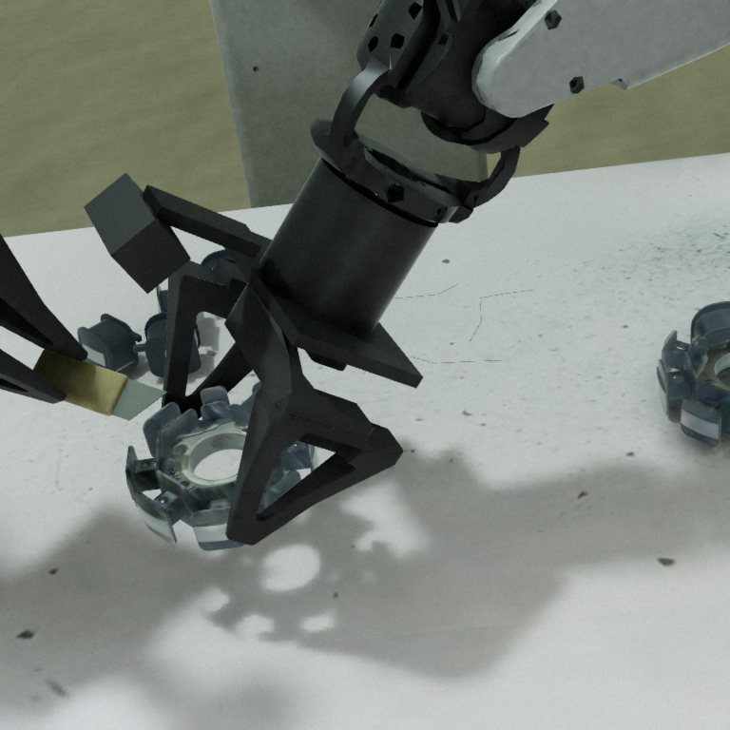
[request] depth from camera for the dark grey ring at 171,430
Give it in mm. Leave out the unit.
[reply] 664
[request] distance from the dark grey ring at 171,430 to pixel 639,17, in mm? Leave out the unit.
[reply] 273
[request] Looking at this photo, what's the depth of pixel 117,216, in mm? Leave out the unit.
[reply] 568
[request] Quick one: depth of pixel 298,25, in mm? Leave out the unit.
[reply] 1029
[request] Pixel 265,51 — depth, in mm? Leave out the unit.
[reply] 1040
